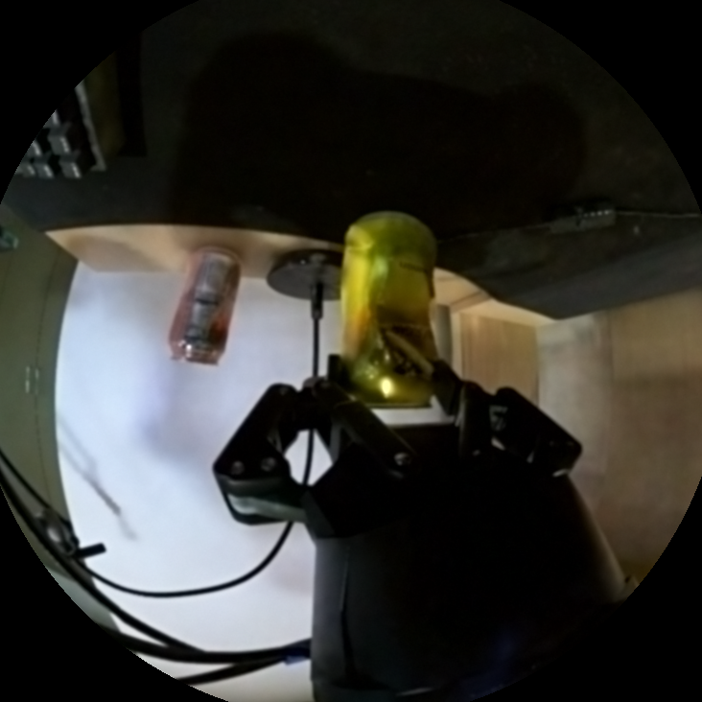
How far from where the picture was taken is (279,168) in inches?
5.13

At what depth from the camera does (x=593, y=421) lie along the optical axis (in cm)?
34.1

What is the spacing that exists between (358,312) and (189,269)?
0.197m

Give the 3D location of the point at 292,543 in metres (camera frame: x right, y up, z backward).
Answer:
(-0.164, -0.550, -0.587)

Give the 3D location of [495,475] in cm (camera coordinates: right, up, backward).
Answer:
(4.7, -4.1, -6.9)

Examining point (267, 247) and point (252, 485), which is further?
point (267, 247)

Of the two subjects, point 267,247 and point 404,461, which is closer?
point 404,461

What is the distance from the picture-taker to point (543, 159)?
0.095 metres

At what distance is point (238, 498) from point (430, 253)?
0.152 metres

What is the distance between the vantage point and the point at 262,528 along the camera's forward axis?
1.862 ft

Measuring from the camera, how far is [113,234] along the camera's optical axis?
169 millimetres

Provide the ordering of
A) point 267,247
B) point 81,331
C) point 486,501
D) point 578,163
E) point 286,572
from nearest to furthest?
point 486,501 → point 578,163 → point 267,247 → point 81,331 → point 286,572

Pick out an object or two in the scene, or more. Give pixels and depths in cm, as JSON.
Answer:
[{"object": "pink soda can", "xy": [211, 265], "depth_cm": 22.1}, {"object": "black inline switch", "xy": [597, 215], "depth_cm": 10.5}, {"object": "black desk lamp", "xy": [295, 280], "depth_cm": 28.2}, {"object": "yellow-green soda can", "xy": [371, 349], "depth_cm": 12.8}]

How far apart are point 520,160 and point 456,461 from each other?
0.167 meters

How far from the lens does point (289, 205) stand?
171mm

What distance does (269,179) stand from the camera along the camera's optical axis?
140 millimetres

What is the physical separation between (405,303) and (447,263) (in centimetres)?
16.3

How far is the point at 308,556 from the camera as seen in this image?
1.948 feet
